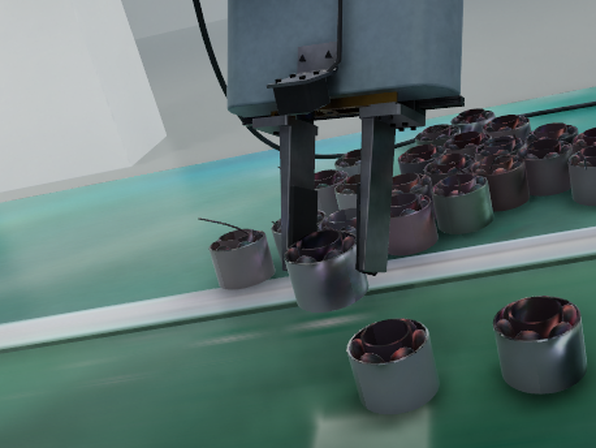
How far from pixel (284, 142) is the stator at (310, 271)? 0.088m.
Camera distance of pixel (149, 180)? 0.965m.
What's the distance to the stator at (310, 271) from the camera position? 0.427m.
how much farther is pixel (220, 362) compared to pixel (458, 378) 0.087m.
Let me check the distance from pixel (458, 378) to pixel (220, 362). 0.164m.
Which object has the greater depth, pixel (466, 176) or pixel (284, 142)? Pixel (466, 176).
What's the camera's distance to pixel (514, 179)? 0.582m.
